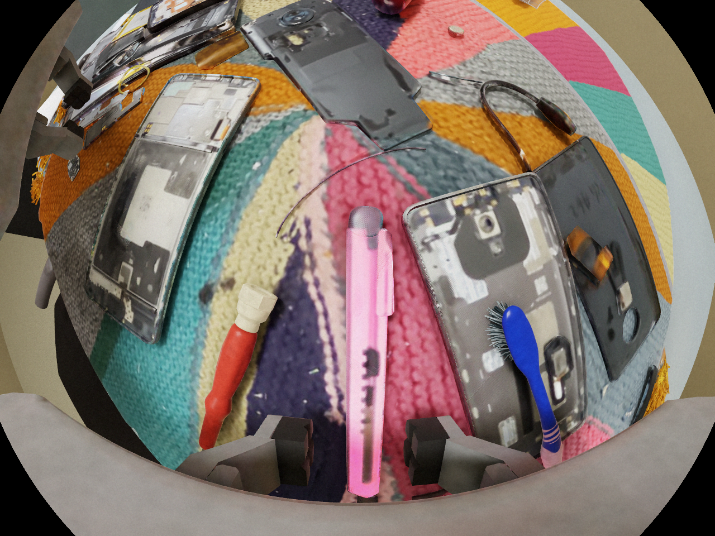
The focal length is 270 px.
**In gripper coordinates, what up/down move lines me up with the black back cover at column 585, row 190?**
Go 0.107 m up.

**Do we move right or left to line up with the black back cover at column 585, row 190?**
Right, as far as I can tell.

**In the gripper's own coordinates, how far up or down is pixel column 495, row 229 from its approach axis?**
You'd move 0.076 m up.

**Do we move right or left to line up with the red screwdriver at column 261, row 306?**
Left, as far as I can tell.

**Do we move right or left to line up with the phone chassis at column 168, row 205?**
Left, as far as I can tell.

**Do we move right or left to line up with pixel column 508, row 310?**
Right, as far as I can tell.

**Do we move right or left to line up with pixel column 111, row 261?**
Left, as far as I can tell.

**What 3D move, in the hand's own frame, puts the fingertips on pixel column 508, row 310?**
Shift 0.060 m right, 0.041 m up and 0.011 m forward.

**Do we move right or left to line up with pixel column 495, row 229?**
Right, as far as I can tell.

